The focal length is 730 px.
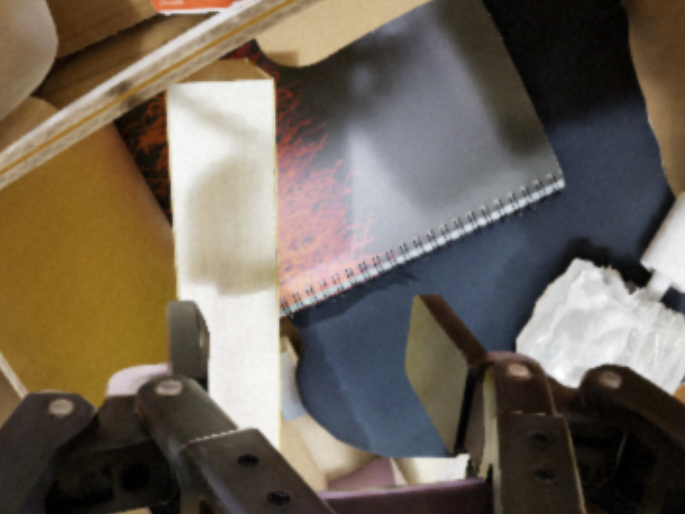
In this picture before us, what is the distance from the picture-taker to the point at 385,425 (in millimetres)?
461

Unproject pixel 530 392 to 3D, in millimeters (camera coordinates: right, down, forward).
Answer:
(34, 24, 127)

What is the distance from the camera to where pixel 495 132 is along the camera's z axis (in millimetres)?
394

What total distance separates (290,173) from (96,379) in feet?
0.640

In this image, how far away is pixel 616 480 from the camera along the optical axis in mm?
140

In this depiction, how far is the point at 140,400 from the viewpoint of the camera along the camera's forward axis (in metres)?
0.118

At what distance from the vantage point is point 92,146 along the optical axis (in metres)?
0.344

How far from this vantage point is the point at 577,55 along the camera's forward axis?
39.9cm

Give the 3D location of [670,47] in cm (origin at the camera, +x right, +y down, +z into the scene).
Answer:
(19.1, -11.6, 37.9)

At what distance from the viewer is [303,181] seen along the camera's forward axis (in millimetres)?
404

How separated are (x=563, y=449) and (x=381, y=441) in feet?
1.226

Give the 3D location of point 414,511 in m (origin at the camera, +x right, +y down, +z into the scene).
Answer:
(0.011, 0.036, 0.100)

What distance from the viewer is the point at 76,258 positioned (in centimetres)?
26.8

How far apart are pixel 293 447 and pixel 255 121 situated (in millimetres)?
320

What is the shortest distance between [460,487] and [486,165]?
12.24 inches

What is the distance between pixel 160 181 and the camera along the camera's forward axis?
406mm
